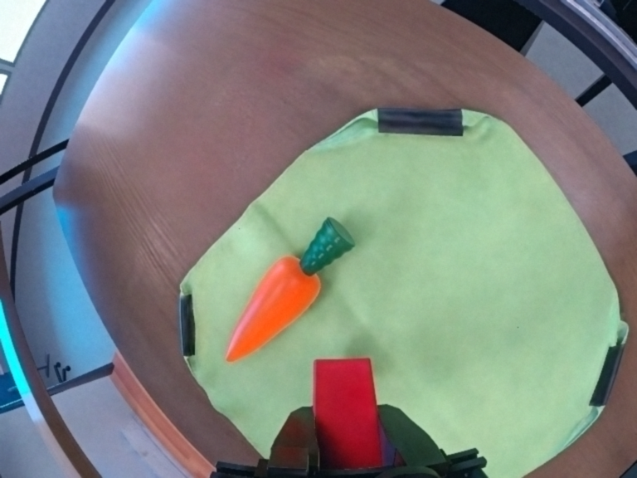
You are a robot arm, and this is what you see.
<question>Sideways, where's the orange carrot compared to the fingertips?</question>
<answer>2.6cm left</answer>
<question>How deep is the orange carrot relative to the fingertips, in the gripper's pointing direction?</question>
<answer>~2.3cm</answer>
<question>Up or down in the image to point at the orange carrot?</question>
<answer>up</answer>
